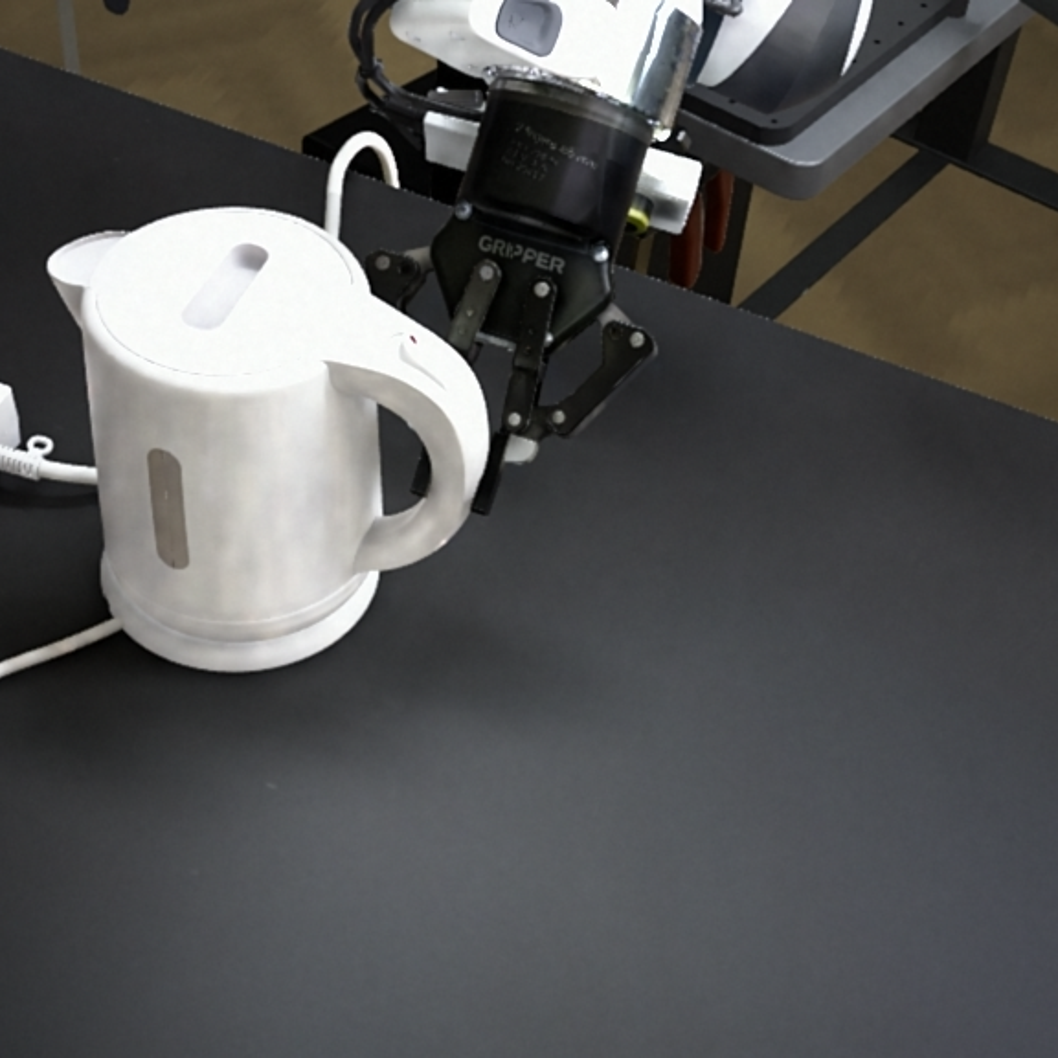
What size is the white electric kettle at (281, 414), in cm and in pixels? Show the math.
True size ~ 19.1 cm
Endpoints: (239, 207), (324, 618)
Apparent size = sqrt((324 - 239)**2 + (618 - 207)**2) = 420 px
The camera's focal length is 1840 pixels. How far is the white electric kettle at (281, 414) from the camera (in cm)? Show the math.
Depth = focal length * true size / apparent size = 1840 * 19.1 / 420 = 83.7 cm
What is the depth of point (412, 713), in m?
0.854
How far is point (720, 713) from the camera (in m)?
0.863
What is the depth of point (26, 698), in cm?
84.9
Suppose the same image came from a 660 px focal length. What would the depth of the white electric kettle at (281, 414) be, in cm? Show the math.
Depth = focal length * true size / apparent size = 660 * 19.1 / 420 = 30.0 cm
